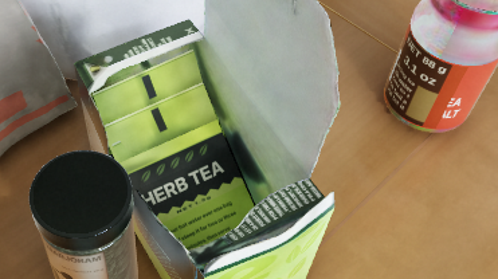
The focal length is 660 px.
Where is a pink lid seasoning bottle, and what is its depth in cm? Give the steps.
Position in the image: (449, 70)
Edges: (405, 34), (493, 73)
Size in the image = √((493 − 405)² + (73 − 34)²) = 96 px
True size ≈ 5.2 cm
Distance from the camera = focal length × true size ÷ size in the image = 660 × 5.2 ÷ 96 = 35.8 cm
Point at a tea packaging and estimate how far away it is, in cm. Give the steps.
Position in the image: (180, 106)
Edges: (151, 104), (167, 141)
Size in the image = √((167 − 151)² + (141 − 104)²) = 40 px
True size ≈ 2.2 cm
Distance from the camera = focal length × true size ÷ size in the image = 660 × 2.2 ÷ 40 = 36.3 cm
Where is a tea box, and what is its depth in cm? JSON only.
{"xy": [278, 69], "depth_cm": 27.7}
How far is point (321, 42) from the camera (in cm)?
23.6
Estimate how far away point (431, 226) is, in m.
0.372
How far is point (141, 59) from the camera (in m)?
0.336
